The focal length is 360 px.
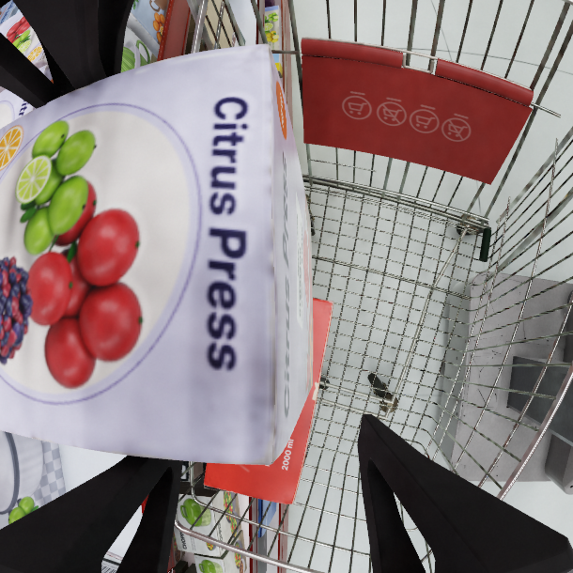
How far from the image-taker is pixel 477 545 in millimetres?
39

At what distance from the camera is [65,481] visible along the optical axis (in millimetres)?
330

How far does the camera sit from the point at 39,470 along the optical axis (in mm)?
295

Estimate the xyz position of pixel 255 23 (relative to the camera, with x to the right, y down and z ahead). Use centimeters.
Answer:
(-6.0, -64.6, 70.8)

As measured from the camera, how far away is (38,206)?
3.36 inches

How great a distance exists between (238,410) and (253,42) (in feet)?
2.85

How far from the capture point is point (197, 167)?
8.0 centimetres

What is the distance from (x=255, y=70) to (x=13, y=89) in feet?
0.26

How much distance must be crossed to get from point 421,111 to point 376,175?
0.70 m

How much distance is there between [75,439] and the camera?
0.242 ft

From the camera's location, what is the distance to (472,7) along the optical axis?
3.442ft

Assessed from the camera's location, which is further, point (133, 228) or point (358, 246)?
point (358, 246)

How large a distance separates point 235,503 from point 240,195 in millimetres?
667

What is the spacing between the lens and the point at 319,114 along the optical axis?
438 mm

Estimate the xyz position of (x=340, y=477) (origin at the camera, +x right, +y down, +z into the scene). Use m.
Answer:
(0.177, 0.584, 0.985)

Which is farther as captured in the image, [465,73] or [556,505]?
[556,505]

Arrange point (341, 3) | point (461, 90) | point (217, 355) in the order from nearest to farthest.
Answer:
point (217, 355) < point (461, 90) < point (341, 3)
